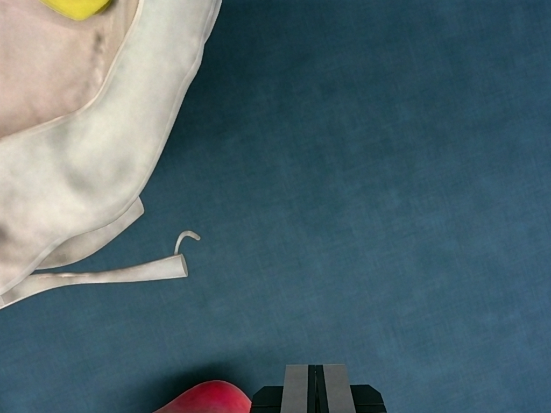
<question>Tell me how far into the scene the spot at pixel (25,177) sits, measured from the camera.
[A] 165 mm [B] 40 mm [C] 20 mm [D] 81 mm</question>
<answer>[A] 165 mm</answer>
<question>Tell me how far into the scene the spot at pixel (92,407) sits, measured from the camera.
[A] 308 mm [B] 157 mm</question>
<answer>[A] 308 mm</answer>
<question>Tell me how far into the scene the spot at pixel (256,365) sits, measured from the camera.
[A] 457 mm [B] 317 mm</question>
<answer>[B] 317 mm</answer>
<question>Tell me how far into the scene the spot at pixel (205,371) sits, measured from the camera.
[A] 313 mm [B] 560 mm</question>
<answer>[A] 313 mm</answer>
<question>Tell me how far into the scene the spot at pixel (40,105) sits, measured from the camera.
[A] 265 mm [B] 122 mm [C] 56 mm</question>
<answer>[A] 265 mm</answer>
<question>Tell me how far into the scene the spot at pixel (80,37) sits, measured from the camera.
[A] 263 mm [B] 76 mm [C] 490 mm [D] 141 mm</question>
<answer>[A] 263 mm</answer>
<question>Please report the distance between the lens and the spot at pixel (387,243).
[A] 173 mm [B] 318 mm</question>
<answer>[B] 318 mm</answer>
